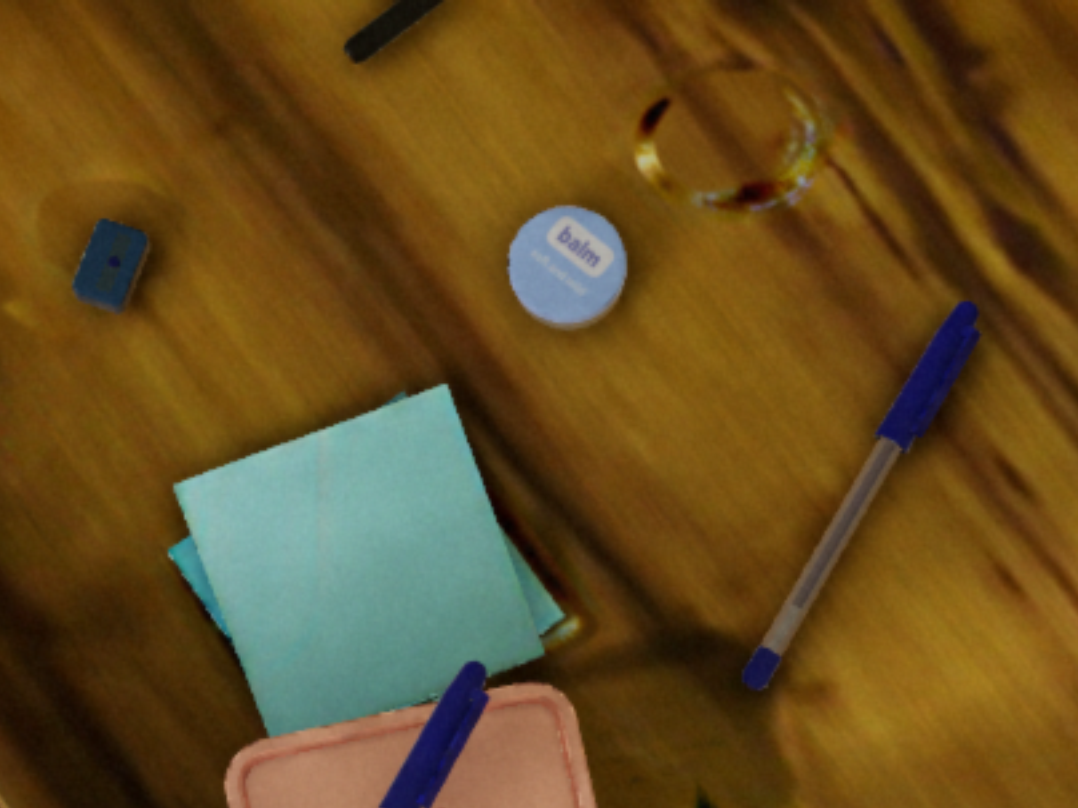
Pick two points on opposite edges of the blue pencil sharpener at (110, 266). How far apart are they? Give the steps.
True span ≈ 2.8 cm
Edge pixels: (95, 306), (126, 227)
Span in the image = sqrt((126 - 95)^2 + (306 - 227)^2) = 85 px
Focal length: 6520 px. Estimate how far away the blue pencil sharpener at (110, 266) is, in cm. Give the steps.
Distance from the camera = focal length * true span / span in the image = 6520 * 2.8 / 85 = 214.8 cm
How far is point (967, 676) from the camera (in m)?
2.09
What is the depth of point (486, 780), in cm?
200.7
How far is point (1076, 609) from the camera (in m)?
2.10
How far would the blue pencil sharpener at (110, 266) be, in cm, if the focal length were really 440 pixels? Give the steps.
Distance from the camera = focal length * true span / span in the image = 440 * 2.8 / 85 = 14.5 cm
